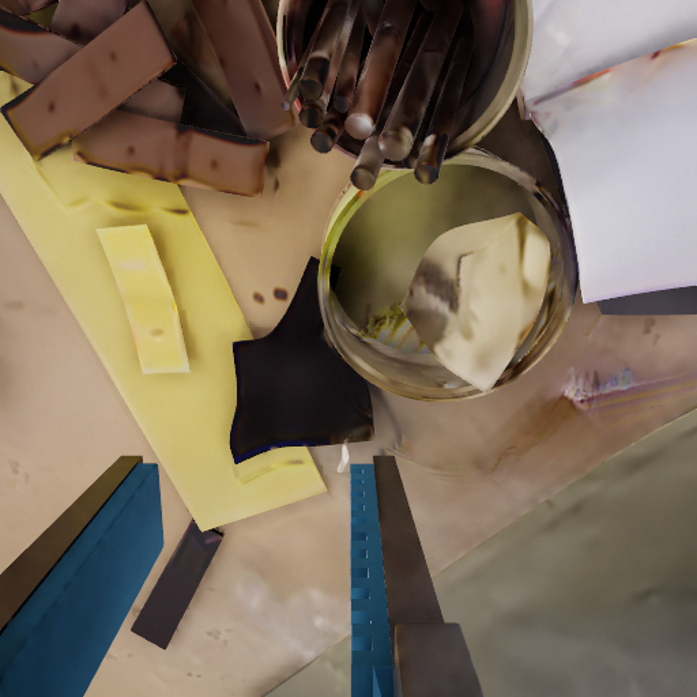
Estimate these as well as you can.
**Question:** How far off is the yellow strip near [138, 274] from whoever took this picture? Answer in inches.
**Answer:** 9.9 in.

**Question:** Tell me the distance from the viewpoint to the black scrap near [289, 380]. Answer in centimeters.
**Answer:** 26.9 cm.

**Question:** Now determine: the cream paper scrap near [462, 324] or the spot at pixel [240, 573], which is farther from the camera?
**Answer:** The spot at pixel [240, 573].

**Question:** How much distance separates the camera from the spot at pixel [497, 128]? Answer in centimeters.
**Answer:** 23.5 cm.

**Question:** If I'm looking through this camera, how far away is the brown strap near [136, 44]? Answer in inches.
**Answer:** 7.8 in.

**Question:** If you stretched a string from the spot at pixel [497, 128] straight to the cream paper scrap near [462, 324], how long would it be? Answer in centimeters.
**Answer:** 7.8 cm.

